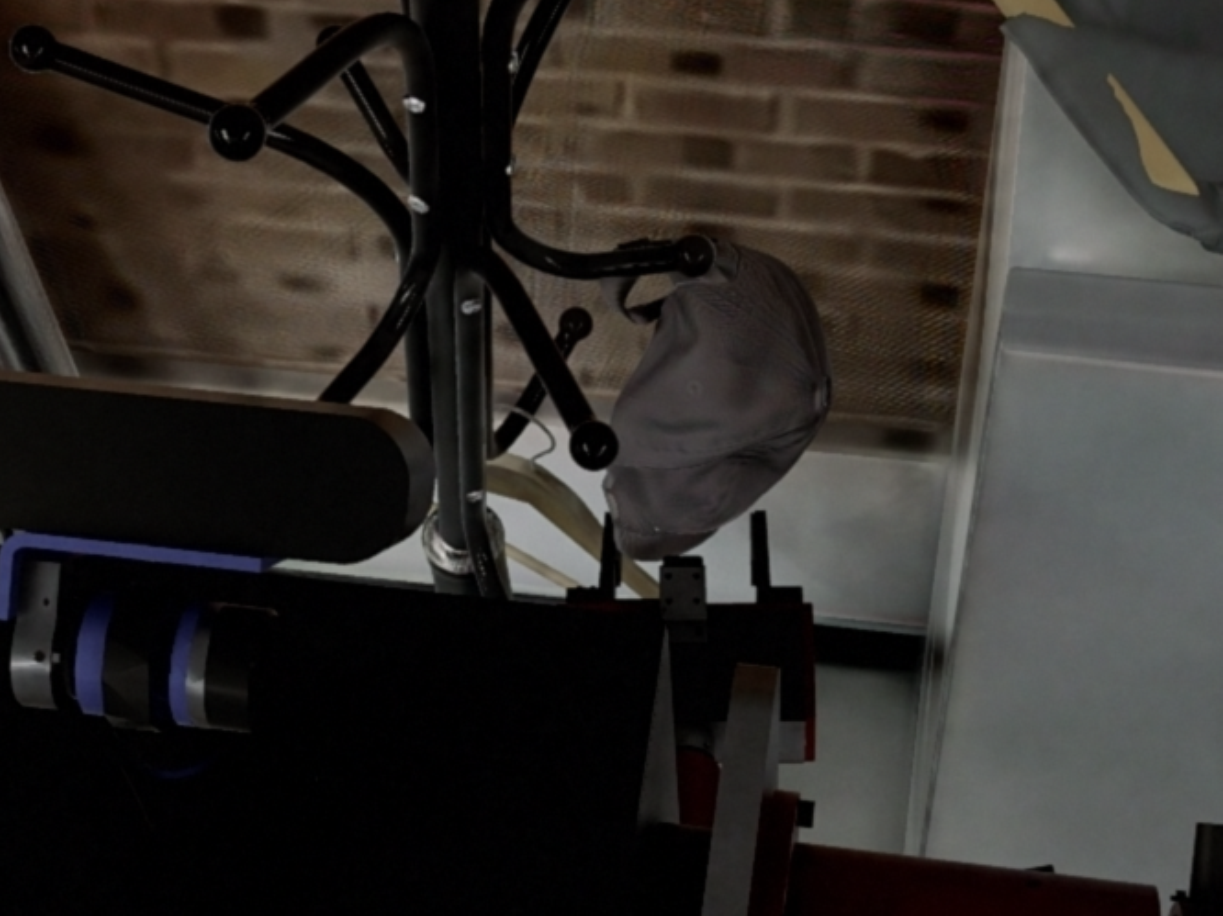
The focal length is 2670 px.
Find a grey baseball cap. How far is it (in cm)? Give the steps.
Pixel: (706, 461)
Endpoints: (617, 399), (831, 397)
Apparent size = sqrt((831 - 617)**2 + (399 - 397)**2) = 214 px
Physical size ~ 11.4 cm
Distance = focal length * physical size / apparent size = 2670 * 11.4 / 214 = 142.2 cm
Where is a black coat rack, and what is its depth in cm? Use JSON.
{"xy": [465, 544], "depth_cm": 172.7}
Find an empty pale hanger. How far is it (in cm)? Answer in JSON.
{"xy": [509, 472], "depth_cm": 178.8}
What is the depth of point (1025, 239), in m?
1.215
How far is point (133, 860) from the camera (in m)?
0.880
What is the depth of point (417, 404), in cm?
156.3
